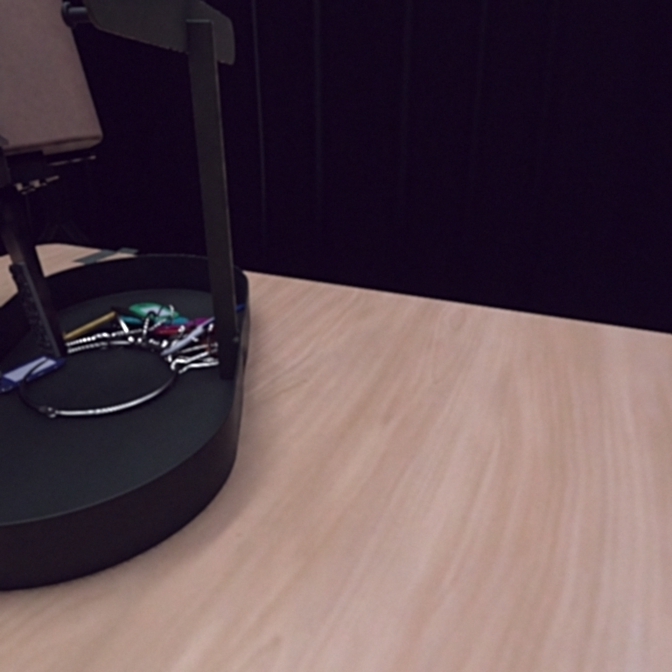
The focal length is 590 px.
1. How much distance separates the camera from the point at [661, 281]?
118.0 cm
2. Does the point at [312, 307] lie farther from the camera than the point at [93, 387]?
yes
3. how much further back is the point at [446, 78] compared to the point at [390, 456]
108.5 cm
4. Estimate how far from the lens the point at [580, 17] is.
111.8 cm
